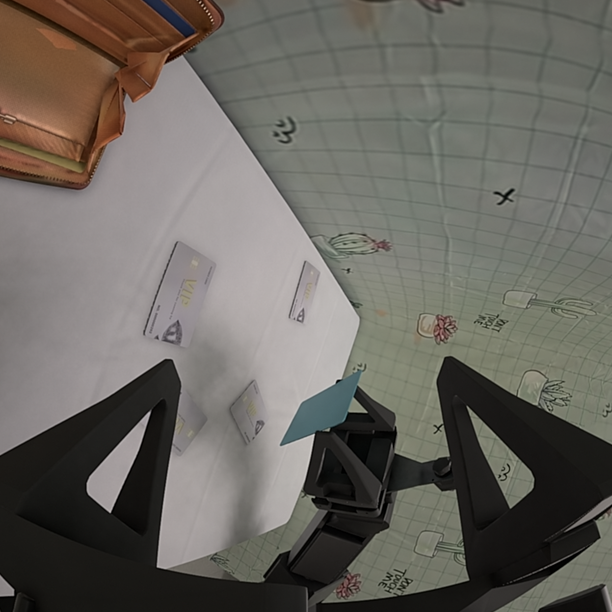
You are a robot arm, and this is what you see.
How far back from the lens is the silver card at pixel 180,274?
about 10 in

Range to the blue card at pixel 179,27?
about 5 in

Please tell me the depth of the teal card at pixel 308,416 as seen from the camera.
about 10 in

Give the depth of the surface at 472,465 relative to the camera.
about 3 in

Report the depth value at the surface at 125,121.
about 7 in

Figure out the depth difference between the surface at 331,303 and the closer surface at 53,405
about 15 in

